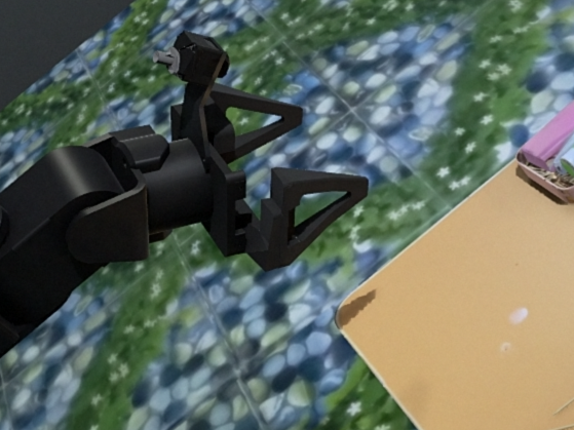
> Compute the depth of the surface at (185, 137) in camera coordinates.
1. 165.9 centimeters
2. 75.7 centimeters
2. 75.7 centimeters
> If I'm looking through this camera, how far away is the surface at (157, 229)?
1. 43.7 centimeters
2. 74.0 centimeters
2. 74.0 centimeters
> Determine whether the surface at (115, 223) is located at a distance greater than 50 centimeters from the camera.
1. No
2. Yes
2. Yes
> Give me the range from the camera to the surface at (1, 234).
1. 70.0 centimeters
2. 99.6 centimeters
1. 70.0 centimeters
